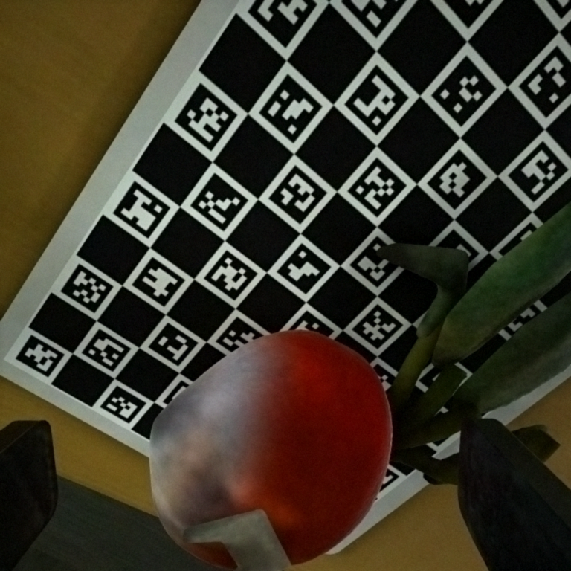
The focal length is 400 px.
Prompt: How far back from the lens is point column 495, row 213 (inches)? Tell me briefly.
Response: The estimated depth of point column 495, row 213 from the camera is 5.8in.

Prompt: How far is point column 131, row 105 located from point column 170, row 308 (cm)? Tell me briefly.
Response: The vector from point column 131, row 105 to point column 170, row 308 has a length of 7.5cm.

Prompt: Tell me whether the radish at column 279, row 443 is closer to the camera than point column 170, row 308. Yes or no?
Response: Yes

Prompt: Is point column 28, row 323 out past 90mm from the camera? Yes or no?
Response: Yes

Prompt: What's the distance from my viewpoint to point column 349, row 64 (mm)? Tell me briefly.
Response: Point column 349, row 64 sits 127mm from the camera.

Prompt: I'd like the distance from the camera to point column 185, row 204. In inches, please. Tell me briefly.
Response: From the viewpoint of this photo, point column 185, row 204 is 5.7in away.

